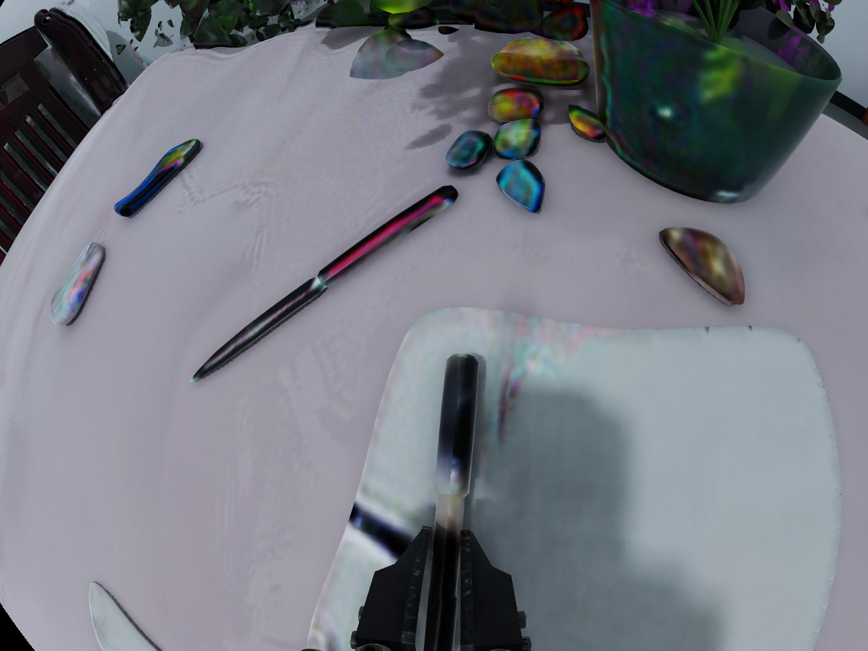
**Question:** How far must the end effector travel sideways and vertically to aim directly at the purple flower vase seen at (722, 121)?
A: left by 13.7 cm, down by 17.6 cm B: right by 13.7 cm, up by 17.6 cm C: left by 13.7 cm, up by 17.6 cm D: right by 13.7 cm, down by 17.6 cm
**Answer:** B

**Question:** fingertips—the gold trinket seen at (525, 66) distance?
A: 107.1 cm B: 57.9 cm C: 31.3 cm
**Answer:** C

**Question:** Left or right: where is the brown trinket seen at (709, 251) relative to the jaws?
A: left B: right
**Answer:** B

**Question:** Please report the left/right offset of the pearly trinket seen at (65, 304) from the gripper.
A: left by 37.4 cm B: right by 37.4 cm
**Answer:** A

**Question:** Which way and how far, on each of its three axes, should the hand travel to reach the blue trinket seen at (528, 179)?
A: right by 4.5 cm, down by 15.6 cm, forward by 10.1 cm B: left by 4.5 cm, down by 15.6 cm, forward by 10.1 cm C: left by 4.5 cm, up by 15.6 cm, forward by 10.1 cm D: right by 4.5 cm, up by 15.6 cm, forward by 10.1 cm
**Answer:** D

